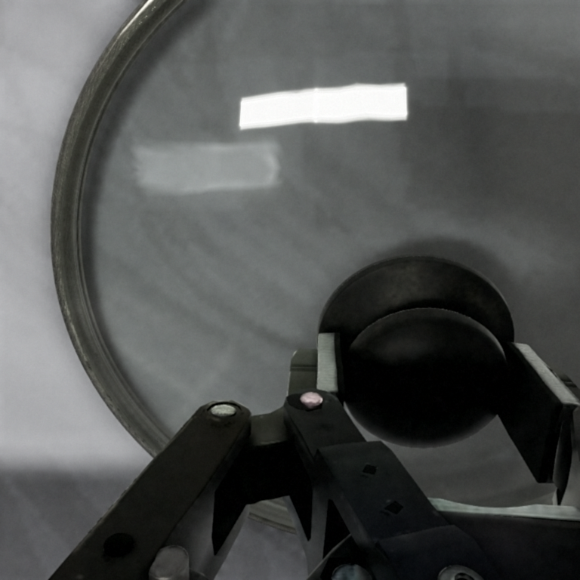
What's the depth to the point at (334, 374)? (in meters)
=> Approximately 0.133 m.
In three-dimensional space, how far apart are the point at (375, 455) and the point at (435, 303)? (in meters)
=> Approximately 0.070 m.
What is the depth value of the point at (435, 303)? (in meters)
=> Approximately 0.154 m.
How far apart, point to point, are the point at (334, 374) and the point at (350, 439)? (in meters)
=> Approximately 0.028 m.
What's farther from the viewpoint: the point at (350, 439) or the point at (424, 350)?
=> The point at (424, 350).
How far is the point at (498, 324) from where the picture was taken? (in meters)
=> Approximately 0.159 m.
